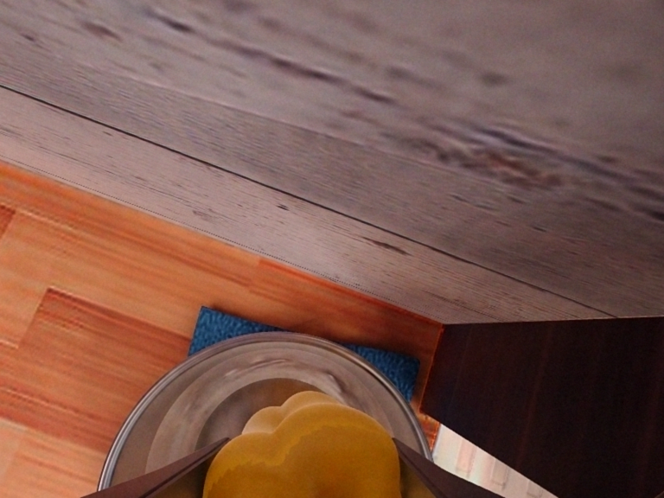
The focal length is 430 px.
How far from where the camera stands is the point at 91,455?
0.20m

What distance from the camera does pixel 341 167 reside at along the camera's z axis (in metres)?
0.07

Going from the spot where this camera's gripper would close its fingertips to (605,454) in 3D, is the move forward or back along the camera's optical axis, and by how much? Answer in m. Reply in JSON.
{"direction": "back", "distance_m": 0.030}

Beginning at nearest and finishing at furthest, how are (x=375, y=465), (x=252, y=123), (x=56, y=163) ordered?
(x=252, y=123) < (x=375, y=465) < (x=56, y=163)

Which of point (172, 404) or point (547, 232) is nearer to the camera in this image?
point (547, 232)

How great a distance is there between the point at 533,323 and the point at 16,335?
0.22 meters

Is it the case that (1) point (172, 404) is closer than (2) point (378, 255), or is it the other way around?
(2) point (378, 255)

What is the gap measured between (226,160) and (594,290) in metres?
0.08

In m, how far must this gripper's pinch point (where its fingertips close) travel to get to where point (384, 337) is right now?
0.10

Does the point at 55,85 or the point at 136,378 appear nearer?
the point at 55,85

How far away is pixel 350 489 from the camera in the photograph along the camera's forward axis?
3.62 inches

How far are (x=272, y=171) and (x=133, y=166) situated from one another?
0.06m

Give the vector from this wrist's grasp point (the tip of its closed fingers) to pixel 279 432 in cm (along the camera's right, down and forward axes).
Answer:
(-0.5, -1.7, -2.7)

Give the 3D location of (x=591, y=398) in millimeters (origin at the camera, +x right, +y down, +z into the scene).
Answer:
(63, 36, 103)

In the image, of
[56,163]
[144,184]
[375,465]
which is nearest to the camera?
[375,465]

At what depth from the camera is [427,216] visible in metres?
0.08

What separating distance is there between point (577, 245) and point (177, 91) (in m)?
0.07

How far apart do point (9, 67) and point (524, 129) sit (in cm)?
9.7

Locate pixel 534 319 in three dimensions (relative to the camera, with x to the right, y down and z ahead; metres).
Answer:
(0.065, 0.023, 0.137)

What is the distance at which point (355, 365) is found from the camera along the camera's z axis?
162 millimetres

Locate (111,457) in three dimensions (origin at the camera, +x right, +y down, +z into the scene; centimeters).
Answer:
(-7.5, 7.1, 14.5)

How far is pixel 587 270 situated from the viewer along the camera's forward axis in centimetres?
8.1

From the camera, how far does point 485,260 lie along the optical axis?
0.319ft

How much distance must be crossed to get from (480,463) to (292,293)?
0.12m

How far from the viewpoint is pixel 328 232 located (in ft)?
0.40

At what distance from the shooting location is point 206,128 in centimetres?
8.0

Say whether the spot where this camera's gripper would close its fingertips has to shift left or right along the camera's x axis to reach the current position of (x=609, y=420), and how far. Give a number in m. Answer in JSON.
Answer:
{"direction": "right", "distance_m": 0.069}
